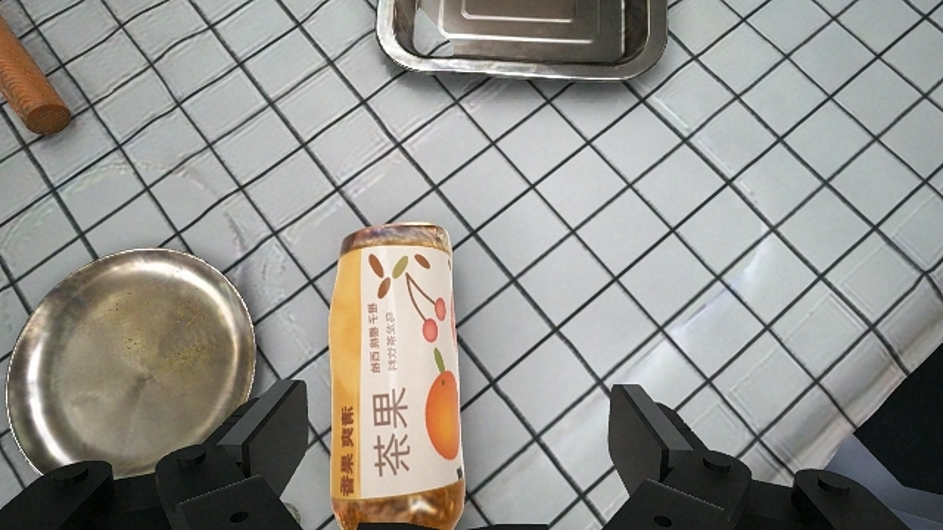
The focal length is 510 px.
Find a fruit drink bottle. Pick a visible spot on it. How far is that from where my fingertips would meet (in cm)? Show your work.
Where the fingertips would meet: at (459, 404), depth ≈ 14.9 cm
Fruit drink bottle: at (401, 270), depth ≈ 24.0 cm
Ahead = object depth − fingertip depth = 24.0 − 14.9 = 9.1 cm
Right of the fingertips ≈ -3.0 cm
Down from the fingertips ≈ -3.9 cm
Total distance = √(ahead² + right² + down²) = √(9.1² + (-3.0)² + (-3.9)²) = 10.3 cm
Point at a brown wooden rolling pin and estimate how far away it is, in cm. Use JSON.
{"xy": [36, 102], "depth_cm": 30.7}
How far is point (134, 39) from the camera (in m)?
0.34
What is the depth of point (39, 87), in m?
0.31
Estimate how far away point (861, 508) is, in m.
0.09
